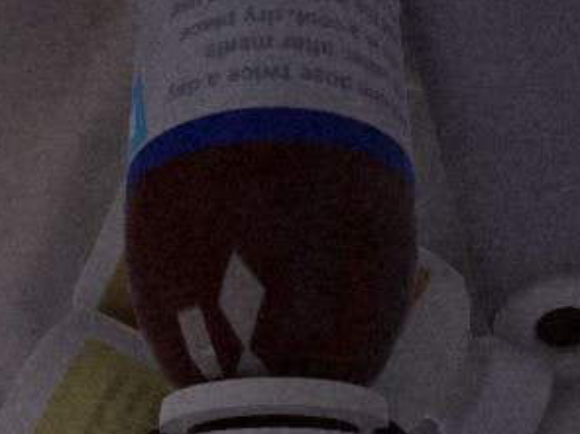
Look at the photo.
- viewer distance to the brown bottle located at (244, 12): 11.2 cm
- direct distance point (523, 105)–point (266, 379): 8.4 cm
- 3D distance between point (34, 97) and the brown bottle located at (244, 12): 6.5 cm
- est. distance point (268, 354) to point (286, 122): 3.0 cm
- extra depth of point (103, 307) over point (286, 122): 6.5 cm
- distance between point (144, 91) and point (103, 307): 6.7 cm
